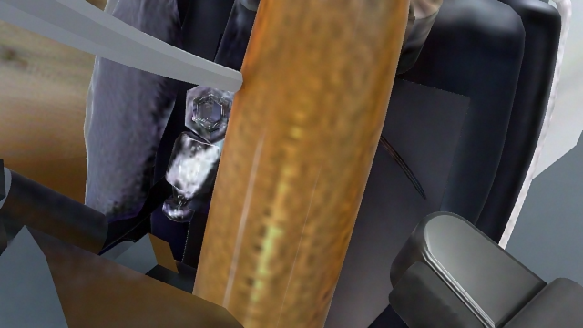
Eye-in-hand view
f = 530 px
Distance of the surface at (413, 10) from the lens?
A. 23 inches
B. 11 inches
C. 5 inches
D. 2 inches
C
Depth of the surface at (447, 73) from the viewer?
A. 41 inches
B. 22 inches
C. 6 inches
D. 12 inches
C
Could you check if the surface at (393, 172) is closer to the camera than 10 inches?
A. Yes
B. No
A
